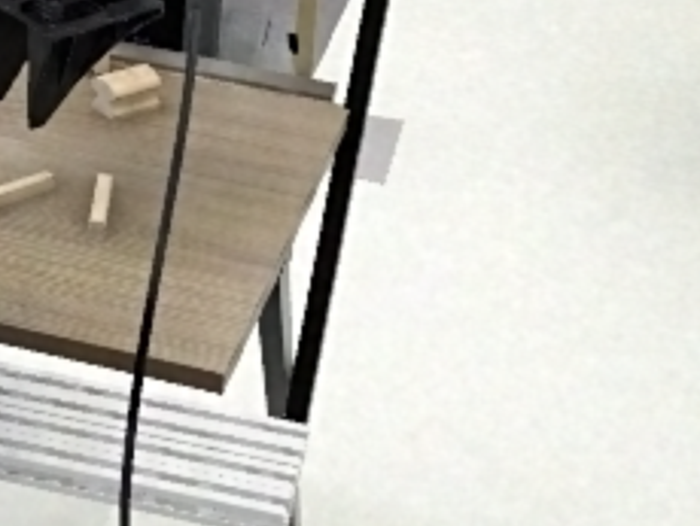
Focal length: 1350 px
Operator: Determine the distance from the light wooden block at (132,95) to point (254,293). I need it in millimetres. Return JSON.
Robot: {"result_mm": 269}
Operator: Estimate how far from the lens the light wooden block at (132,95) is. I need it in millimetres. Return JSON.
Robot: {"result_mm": 1078}
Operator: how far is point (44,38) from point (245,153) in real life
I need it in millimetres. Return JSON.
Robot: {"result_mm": 240}
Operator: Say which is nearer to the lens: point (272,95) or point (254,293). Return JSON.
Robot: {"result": "point (254,293)"}
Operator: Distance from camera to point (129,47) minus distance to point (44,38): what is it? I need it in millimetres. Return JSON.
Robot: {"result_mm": 351}
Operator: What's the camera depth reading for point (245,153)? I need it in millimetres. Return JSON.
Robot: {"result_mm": 1058}
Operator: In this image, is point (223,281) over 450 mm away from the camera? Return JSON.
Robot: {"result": true}
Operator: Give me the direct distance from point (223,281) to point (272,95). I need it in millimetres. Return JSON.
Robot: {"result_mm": 302}
